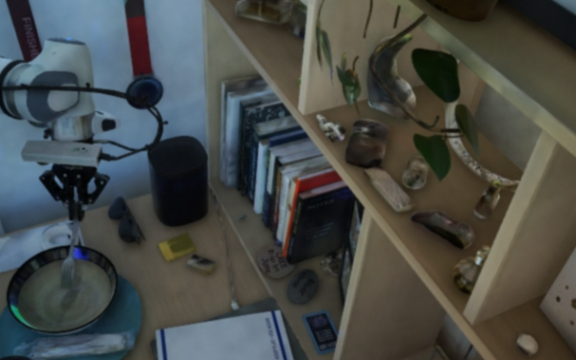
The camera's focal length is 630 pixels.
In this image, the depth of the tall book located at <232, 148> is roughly 1.4 meters.
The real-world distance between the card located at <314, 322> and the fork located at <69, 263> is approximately 0.5 meters.
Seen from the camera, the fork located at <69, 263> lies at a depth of 1.2 meters.
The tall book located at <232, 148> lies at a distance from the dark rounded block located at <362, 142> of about 0.6 meters.
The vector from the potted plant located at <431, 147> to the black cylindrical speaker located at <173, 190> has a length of 0.8 meters.
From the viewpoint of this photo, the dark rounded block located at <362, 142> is 0.8 meters away.
